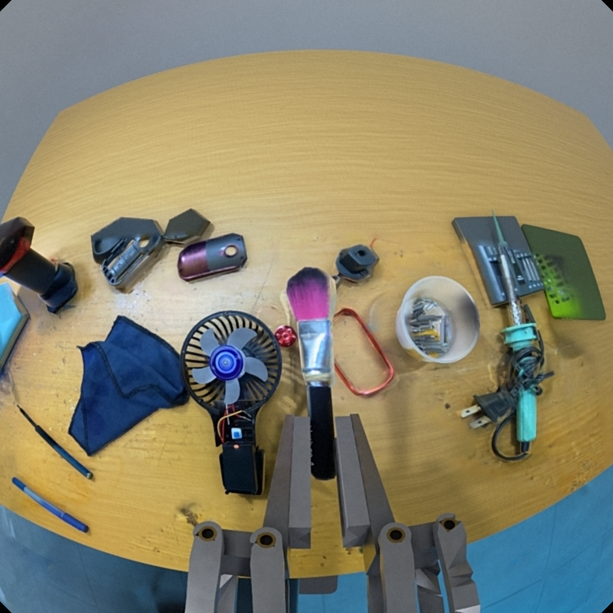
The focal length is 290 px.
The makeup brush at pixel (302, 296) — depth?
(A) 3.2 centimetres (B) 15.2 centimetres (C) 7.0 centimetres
B
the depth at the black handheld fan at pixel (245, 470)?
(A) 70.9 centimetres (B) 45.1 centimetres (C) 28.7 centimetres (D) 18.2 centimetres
D
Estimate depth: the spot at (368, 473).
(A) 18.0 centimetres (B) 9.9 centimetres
B
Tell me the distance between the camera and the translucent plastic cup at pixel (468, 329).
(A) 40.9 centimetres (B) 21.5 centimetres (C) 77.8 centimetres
B
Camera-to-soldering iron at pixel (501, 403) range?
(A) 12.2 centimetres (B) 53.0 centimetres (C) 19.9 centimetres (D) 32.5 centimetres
C
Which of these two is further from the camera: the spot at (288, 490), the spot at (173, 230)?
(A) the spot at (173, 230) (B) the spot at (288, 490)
A
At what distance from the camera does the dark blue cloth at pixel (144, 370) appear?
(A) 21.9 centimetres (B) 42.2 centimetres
A
